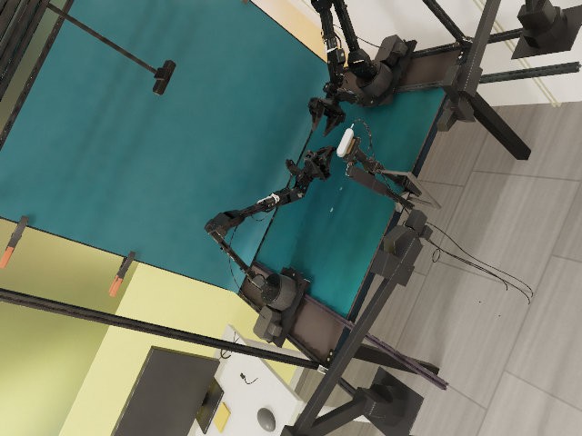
how far away is the mouse at 269,421 from the camera in this shot
Answer in feet. Number only.

4.6

Estimate the distance that separates the surface at 6,44 and the screen at 162,397. Answer in feet. Number only.

4.6

As seen in the photo, which lies farther from the camera: the surface at 329,160 or the surface at 270,54?

surface at 270,54

